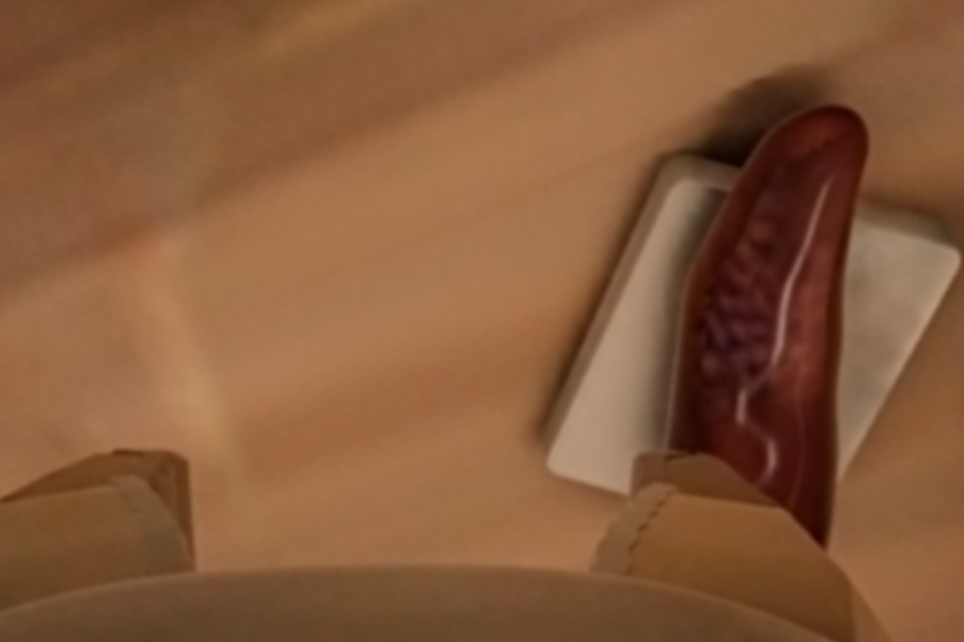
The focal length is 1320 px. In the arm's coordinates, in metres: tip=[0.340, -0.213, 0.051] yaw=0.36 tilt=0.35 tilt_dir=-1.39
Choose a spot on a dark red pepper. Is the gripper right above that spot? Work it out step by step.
Dark red pepper: at (782, 239)
Going straight down, the gripper lands at: (479, 161)
Error right in the picture ≈ 0.069 m
Error up in the picture ≈ 0.001 m
Picture right, in the arm's axes = (cos(yaw), sin(yaw)) = (cos(0.36), sin(0.36)) = (0.936, 0.352)
Picture up, in the arm's axes = (-sin(yaw), cos(yaw)) = (-0.352, 0.936)
Move = error right × picture right + error up × picture up = 0.069 × (0.936, 0.352) + 0.001 × (-0.352, 0.936) = (0.064, 0.025) m
Target = tip + move = (0.340, -0.213) + (0.064, 0.025) = (0.404, -0.188) m
Length of the move = √(0.064² + 0.025²) = 0.069 m
Lined up (within 0.02 m)? 0.069 ≥ 0.02, so no
